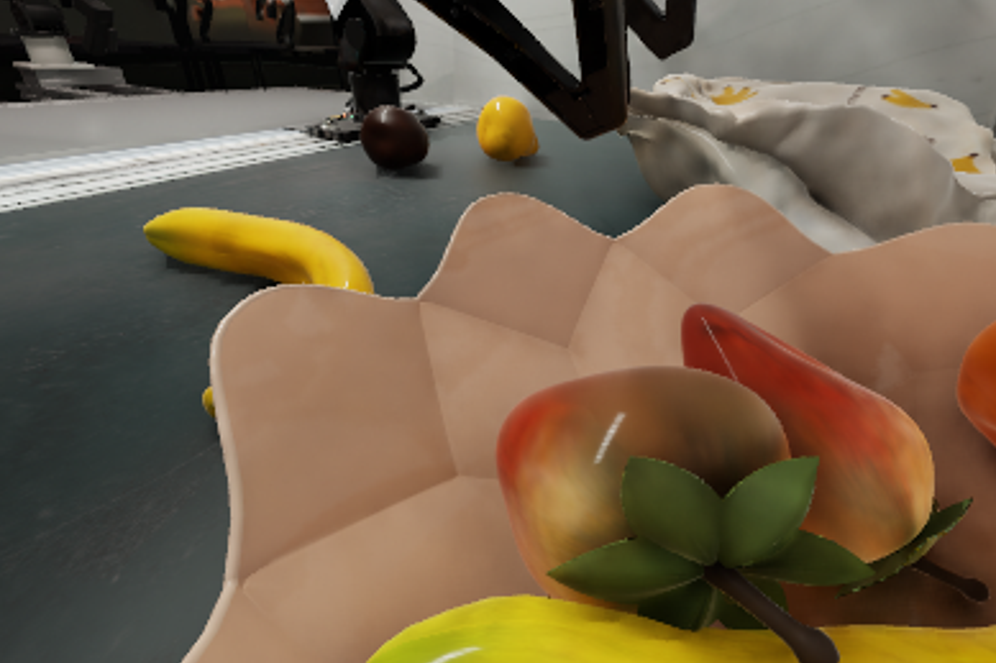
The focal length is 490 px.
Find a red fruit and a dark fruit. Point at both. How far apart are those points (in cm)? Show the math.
Red fruit: pixel (725, 503), depth ≈ 6.5 cm
Dark fruit: pixel (403, 149), depth ≈ 46.1 cm
Gap across the image ≈ 24.3 cm
Depth gap = 46.1 - 6.5 = 39.6 cm
Distance = √(gap across the image² + depth gap²) = √(24.3² + 39.6²) = 46.5 cm
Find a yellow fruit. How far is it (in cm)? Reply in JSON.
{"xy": [505, 139], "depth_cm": 52.1}
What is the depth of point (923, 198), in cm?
30.9
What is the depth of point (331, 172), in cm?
47.2
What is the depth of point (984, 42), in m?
0.621
